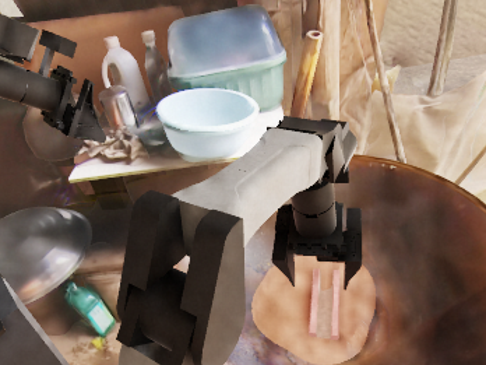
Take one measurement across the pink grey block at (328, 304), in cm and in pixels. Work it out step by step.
Real span ≈ 4.5 cm
Edge pixels: (311, 304), (339, 304)
Apparent span = 339 - 311 = 28 px
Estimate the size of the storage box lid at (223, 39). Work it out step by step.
Real span ≈ 29.6 cm
Edge pixels: (167, 52), (275, 28)
Apparent span = √((275 - 167)² + (52 - 28)²) = 111 px
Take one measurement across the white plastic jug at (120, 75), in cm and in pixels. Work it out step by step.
Real span ≈ 12.1 cm
Edge pixels: (103, 81), (139, 69)
Apparent span = √((139 - 103)² + (81 - 69)²) = 38 px
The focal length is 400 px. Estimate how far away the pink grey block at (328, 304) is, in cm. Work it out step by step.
Depth = focal length · real span / apparent span = 400 · 4.5 / 28 = 64.3 cm
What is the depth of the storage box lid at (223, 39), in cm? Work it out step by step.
Depth = focal length · real span / apparent span = 400 · 29.6 / 111 = 106.7 cm
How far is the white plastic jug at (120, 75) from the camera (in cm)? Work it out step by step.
Depth = focal length · real span / apparent span = 400 · 12.1 / 38 = 127.4 cm
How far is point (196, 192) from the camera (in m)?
0.330
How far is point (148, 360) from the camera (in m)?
0.312
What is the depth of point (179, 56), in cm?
108.4
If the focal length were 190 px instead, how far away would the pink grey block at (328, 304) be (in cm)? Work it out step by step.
Depth = focal length · real span / apparent span = 190 · 4.5 / 28 = 30.5 cm
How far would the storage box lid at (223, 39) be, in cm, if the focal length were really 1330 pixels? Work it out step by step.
Depth = focal length · real span / apparent span = 1330 · 29.6 / 111 = 354.7 cm
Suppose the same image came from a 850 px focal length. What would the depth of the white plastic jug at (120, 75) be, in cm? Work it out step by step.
Depth = focal length · real span / apparent span = 850 · 12.1 / 38 = 270.7 cm
